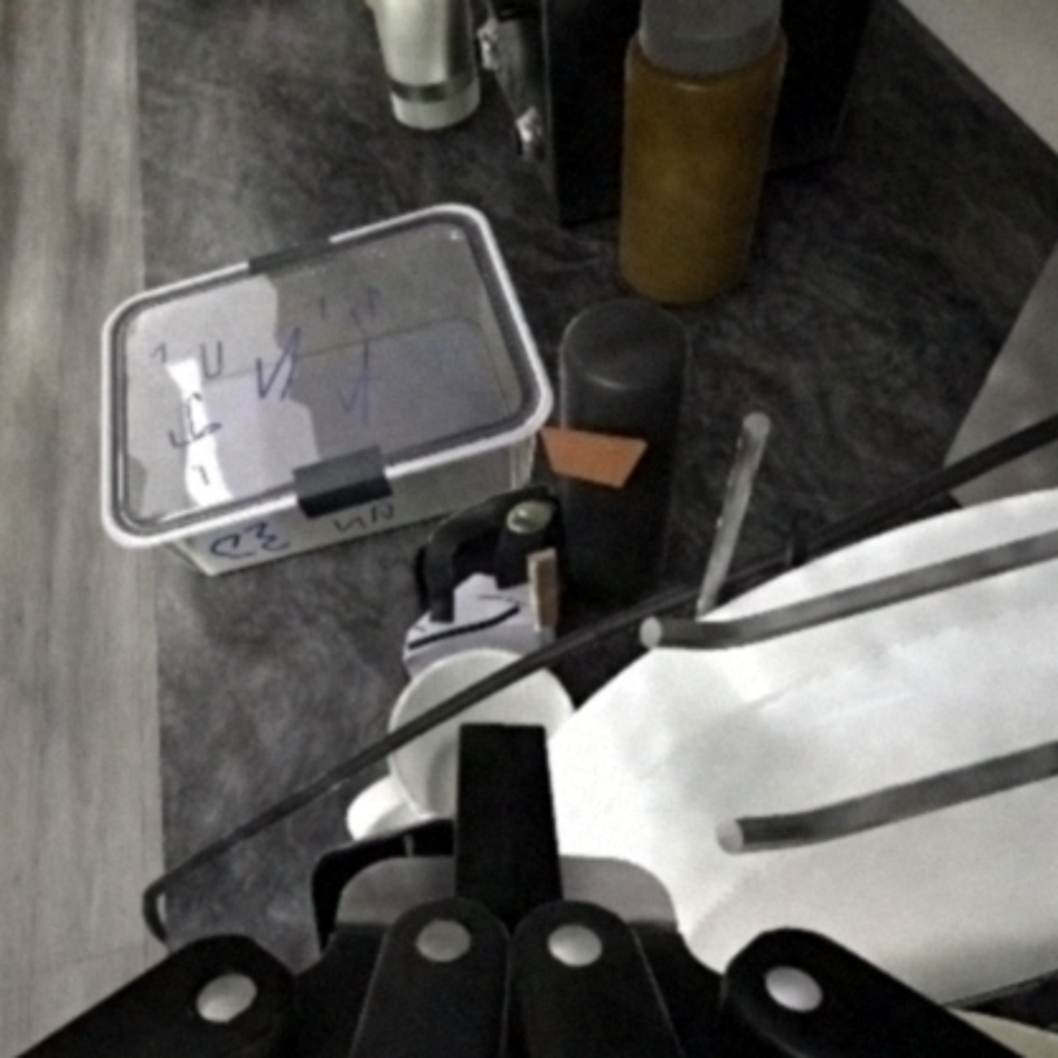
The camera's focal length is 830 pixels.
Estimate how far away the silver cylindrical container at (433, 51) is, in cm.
71.3
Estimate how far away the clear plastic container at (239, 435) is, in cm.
50.4
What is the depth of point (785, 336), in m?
0.586
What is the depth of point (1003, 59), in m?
0.517
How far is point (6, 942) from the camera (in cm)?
130.8
